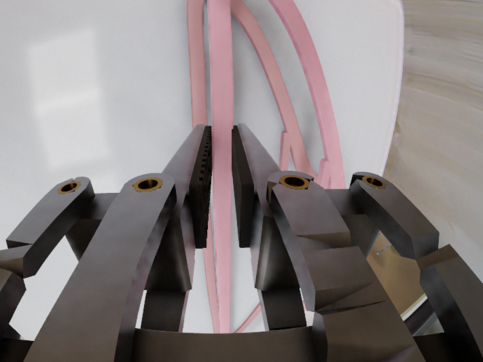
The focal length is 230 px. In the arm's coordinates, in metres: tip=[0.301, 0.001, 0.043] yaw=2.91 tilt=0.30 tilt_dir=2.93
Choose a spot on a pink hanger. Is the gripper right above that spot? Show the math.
Pink hanger: at (285, 105)
Going straight down, the gripper lands at: (204, 129)
Offset right in the picture ~ 0.058 m
Offset up in the picture ~ 0.014 m
Picture right, in the arm's axes = (cos(yaw), sin(yaw)) = (cos(2.91), sin(2.91)) = (-0.973, 0.230)
Picture up, in the arm's axes = (-sin(yaw), cos(yaw)) = (-0.230, -0.973)
Move = offset right * picture right + offset up * picture up = 0.058 * (-0.973, 0.230) + 0.014 * (-0.230, -0.973) = (-0.060, 0.000) m
New position = tip + move = (0.301, 0.001) + (-0.060, 0.000) = (0.241, 0.001) m
Distance to move = sqrt((-0.060)**2 + 0.000**2) = 0.060 m
Lined up (within 0.02 m)? 0.060 >= 0.02, so no
